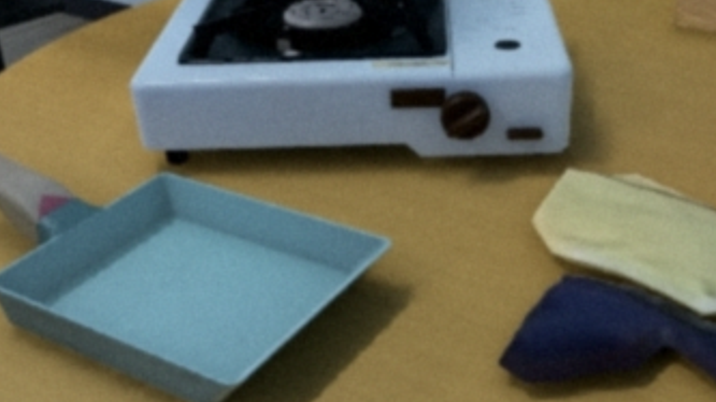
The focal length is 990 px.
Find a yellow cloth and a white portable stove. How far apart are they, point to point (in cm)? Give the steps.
Yellow cloth: at (650, 243), depth ≈ 64.2 cm
White portable stove: at (422, 108), depth ≈ 75.7 cm
Gap in the image plane ≈ 17.5 cm
Depth gap = 75.7 - 64.2 = 11.5 cm
Straight-line distance = sqrt(gap in the image plane^2 + depth gap^2) = sqrt(17.5^2 + 11.5^2) = 20.9 cm
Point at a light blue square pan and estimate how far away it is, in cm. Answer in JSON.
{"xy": [207, 321], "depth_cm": 61.5}
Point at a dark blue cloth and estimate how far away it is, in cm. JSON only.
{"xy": [594, 332], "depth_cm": 57.3}
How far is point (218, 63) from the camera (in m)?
0.776
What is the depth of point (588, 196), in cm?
71.0
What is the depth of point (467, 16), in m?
0.851
